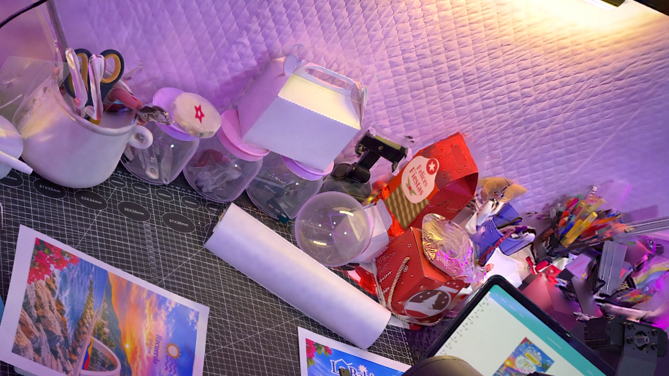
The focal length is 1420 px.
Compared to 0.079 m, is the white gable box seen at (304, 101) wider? Yes
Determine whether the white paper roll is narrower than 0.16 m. Yes
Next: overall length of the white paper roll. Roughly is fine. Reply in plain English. Tip to tip, the white paper roll measures about 0.3 m.
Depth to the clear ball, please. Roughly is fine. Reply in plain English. In camera coordinates, the clear ball has a depth of 2.2 m.
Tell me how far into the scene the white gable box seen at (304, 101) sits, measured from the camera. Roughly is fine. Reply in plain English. The white gable box seen at (304, 101) has a depth from the camera of 2.1 m.
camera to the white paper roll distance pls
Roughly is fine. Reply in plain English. Looking through the camera, the white paper roll is about 2.1 m away.
